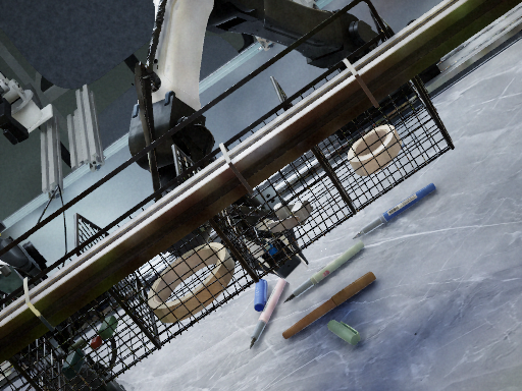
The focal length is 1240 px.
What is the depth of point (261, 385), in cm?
147.6
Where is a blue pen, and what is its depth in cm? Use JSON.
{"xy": [389, 214], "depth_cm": 158.7}
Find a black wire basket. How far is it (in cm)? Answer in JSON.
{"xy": [387, 33], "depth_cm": 102.3}
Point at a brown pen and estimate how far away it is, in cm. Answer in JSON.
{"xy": [310, 317], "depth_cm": 150.9}
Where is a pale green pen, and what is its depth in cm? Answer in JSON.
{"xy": [345, 258], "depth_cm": 157.3}
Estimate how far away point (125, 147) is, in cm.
234.4
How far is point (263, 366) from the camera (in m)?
1.505
